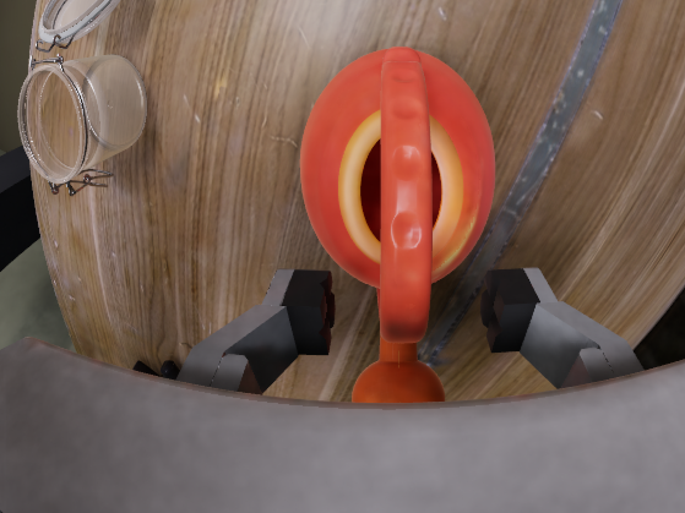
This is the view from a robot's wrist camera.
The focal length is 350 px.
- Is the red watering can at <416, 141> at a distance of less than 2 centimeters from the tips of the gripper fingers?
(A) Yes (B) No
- B
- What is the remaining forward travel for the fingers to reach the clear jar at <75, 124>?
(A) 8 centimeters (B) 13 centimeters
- B
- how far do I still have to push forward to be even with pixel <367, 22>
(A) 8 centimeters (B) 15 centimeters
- B
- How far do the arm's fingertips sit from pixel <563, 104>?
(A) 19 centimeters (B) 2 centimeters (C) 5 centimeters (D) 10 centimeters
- A
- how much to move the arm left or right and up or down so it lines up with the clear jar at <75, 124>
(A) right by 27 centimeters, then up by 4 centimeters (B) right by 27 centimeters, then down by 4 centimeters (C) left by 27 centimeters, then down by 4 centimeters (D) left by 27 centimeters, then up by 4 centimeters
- D
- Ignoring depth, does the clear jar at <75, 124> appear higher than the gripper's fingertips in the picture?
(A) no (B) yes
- B
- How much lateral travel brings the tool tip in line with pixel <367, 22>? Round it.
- left by 2 centimeters
